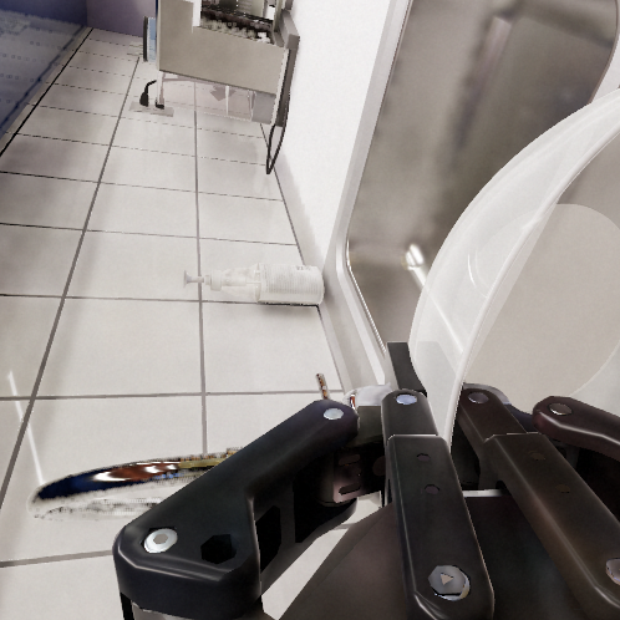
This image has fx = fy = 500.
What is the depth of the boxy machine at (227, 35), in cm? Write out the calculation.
True size ~ 29.9 cm
Endpoints: (155, 22), (297, 49)
Size in pixels = sqrt((297 - 155)**2 + (49 - 22)**2) = 145 px
Distance = focal length * true size / size in pixels = 500 * 29.9 / 145 = 103.1 cm
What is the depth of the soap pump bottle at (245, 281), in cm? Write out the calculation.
True size ~ 22.5 cm
Endpoints: (183, 278), (323, 286)
Size in pixels = sqrt((323 - 183)**2 + (286 - 278)**2) = 140 px
Distance = focal length * true size / size in pixels = 500 * 22.5 / 140 = 80.4 cm
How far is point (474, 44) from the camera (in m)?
0.624
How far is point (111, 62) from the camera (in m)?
1.749
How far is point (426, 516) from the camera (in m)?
0.079
